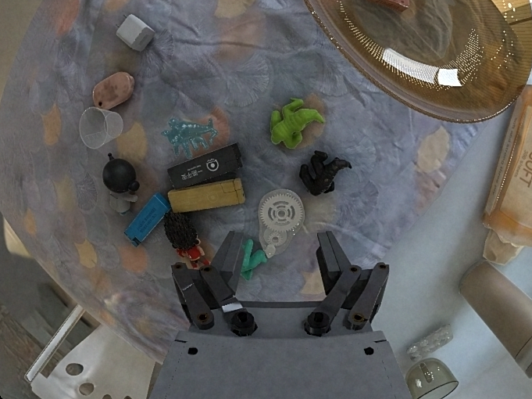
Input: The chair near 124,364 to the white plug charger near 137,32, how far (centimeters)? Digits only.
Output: 79.4
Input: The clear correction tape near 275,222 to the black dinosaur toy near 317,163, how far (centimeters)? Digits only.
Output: 7.3
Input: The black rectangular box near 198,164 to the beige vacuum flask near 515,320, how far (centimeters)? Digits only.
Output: 41.4
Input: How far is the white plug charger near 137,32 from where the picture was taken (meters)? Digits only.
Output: 0.190
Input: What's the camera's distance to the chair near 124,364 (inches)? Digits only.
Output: 17.7
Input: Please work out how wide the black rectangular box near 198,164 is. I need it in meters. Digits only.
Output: 0.024
